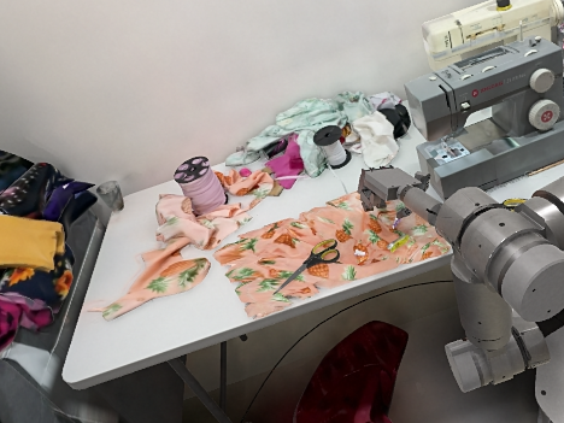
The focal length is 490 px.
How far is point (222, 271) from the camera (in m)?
1.303
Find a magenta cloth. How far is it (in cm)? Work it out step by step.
Pixel: (281, 164)
Opposite edges: (275, 178), (299, 148)
Span in pixels = sqrt((299 - 275)**2 + (178 - 148)**2) = 38 px
Actual span ~ 12.4 cm
Distance = focal length * actual span / span in pixels = 490 * 12.4 / 38 = 159.9 cm
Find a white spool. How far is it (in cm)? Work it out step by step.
Pixel: (338, 157)
Opposite edges: (323, 126), (341, 167)
Span in pixels = sqrt((341 - 323)**2 + (167 - 126)**2) = 45 px
Actual span ~ 14.1 cm
Distance = focal length * actual span / span in pixels = 490 * 14.1 / 45 = 153.5 cm
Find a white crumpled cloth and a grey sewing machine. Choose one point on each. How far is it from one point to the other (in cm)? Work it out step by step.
White crumpled cloth: pixel (379, 128), depth ~ 152.7 cm
Grey sewing machine: pixel (526, 66), depth ~ 116.6 cm
Gap across the image ~ 34.8 cm
Depth gap = 152.7 - 116.6 = 36.1 cm
Distance = sqrt(gap across the image**2 + depth gap**2) = sqrt(34.8**2 + 36.1**2) = 50.1 cm
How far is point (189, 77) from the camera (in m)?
1.560
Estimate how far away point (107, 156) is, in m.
1.652
